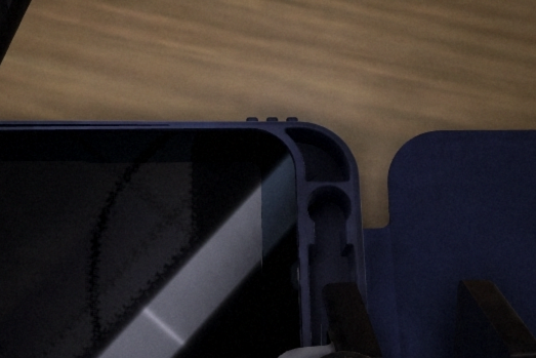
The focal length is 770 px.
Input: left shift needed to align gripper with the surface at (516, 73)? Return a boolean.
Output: false
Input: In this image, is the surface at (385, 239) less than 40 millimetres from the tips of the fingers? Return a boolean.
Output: true
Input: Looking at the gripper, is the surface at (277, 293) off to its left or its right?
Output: Left for the surface at (277, 293).
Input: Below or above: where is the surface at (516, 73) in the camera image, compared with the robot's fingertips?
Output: In the camera image, the surface at (516, 73) is above the robot's fingertips.
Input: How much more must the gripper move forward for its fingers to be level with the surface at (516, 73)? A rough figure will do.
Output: Around 5 centimetres to go.
